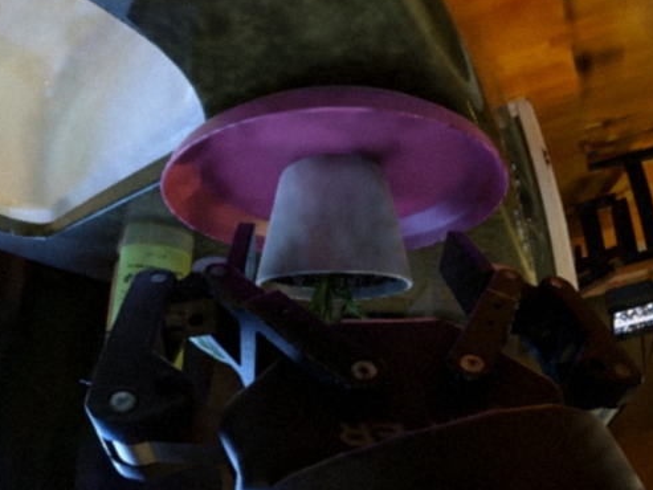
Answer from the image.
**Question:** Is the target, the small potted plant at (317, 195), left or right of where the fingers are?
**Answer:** left

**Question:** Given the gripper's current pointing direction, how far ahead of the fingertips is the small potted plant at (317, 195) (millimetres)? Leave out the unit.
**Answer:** 5

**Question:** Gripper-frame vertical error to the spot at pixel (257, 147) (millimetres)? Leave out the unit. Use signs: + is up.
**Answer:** +36

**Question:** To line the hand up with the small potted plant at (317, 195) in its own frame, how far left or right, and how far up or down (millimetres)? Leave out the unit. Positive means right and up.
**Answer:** [-15, +18]

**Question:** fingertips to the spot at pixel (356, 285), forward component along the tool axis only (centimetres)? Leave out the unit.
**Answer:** 2

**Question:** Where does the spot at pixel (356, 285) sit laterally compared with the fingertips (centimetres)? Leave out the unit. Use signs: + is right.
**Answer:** +1

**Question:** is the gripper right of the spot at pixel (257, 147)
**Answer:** yes

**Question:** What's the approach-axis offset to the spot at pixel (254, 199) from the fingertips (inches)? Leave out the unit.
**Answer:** 3

